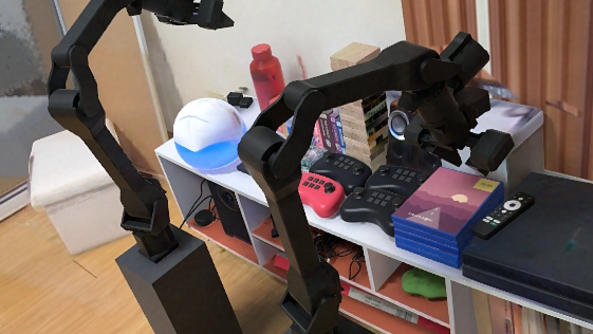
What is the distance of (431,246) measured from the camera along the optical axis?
41.53 inches

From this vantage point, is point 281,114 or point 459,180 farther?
point 459,180

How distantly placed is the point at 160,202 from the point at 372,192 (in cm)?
42.5

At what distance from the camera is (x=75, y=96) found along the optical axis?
102.8 centimetres

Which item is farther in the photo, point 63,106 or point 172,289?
point 172,289

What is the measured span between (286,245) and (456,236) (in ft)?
1.03

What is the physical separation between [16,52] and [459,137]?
173.3 centimetres

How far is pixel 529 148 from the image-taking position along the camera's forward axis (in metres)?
1.10

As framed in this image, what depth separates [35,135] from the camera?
2.23 meters

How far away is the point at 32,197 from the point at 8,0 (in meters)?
0.71

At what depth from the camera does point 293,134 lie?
2.422ft

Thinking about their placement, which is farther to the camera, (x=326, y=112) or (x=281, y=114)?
(x=326, y=112)

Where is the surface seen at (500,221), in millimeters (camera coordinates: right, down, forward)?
(349, 93, 1016)

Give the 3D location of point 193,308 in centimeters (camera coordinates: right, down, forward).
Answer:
(-21.9, 30.2, 129.8)

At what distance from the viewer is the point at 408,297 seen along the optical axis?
1.19 m

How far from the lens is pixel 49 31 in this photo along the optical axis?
2172 millimetres

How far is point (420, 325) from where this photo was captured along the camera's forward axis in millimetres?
1260
